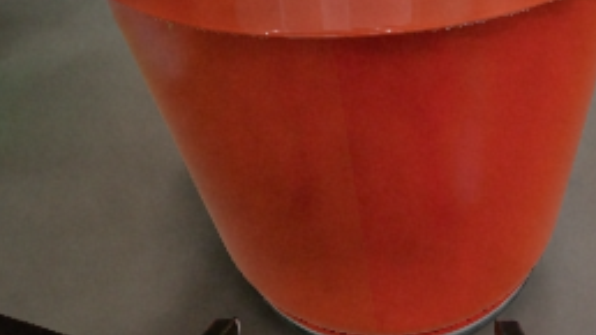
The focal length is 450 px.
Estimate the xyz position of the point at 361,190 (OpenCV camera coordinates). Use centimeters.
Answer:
(1.9, 0.6, 12.5)

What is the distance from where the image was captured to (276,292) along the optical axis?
194mm

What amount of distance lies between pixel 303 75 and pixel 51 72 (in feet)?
1.361

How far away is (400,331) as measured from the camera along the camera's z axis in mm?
182

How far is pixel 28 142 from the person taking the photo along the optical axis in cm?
38.5

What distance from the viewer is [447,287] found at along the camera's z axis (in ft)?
0.526

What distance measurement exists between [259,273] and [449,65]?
12.6 cm

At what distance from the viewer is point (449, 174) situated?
119mm

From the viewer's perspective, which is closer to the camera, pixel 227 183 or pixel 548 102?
pixel 548 102

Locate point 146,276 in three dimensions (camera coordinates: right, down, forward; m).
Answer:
(-0.080, 0.060, 0.277)

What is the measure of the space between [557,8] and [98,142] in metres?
0.344

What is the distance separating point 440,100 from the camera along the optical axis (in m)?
0.102

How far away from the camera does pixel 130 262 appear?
0.286 m

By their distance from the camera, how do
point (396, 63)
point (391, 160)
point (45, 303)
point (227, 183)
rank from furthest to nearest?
point (45, 303) → point (227, 183) → point (391, 160) → point (396, 63)

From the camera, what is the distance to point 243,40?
0.101 m

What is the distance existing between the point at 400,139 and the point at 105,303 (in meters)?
0.218

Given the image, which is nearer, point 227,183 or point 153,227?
point 227,183
